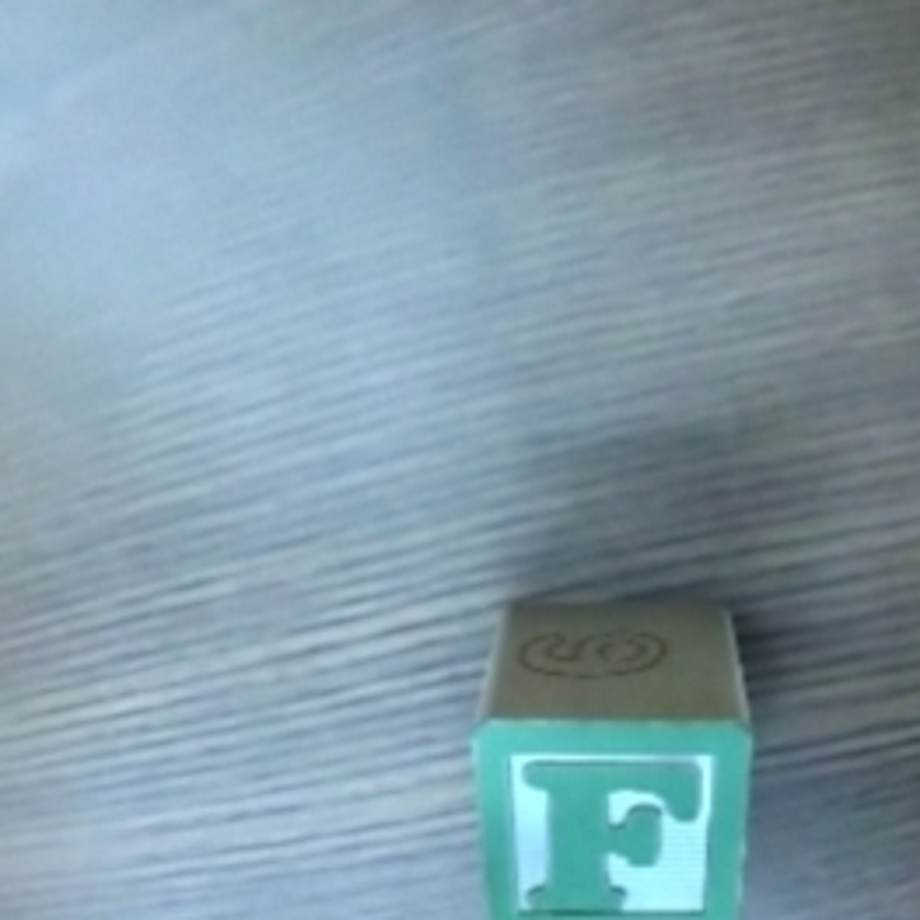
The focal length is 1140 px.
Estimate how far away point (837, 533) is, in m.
0.14
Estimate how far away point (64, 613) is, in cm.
14.7
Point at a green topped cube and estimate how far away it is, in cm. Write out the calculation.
Location: (655, 729)
Edge pixels: (476, 769), (748, 769)
Size in the image = 748 − 476 = 272 px
Actual size ≈ 2.9 cm
Distance from the camera = focal length × actual size / size in the image = 1140 × 2.9 / 272 = 12.2 cm
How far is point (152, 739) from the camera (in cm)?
15.6
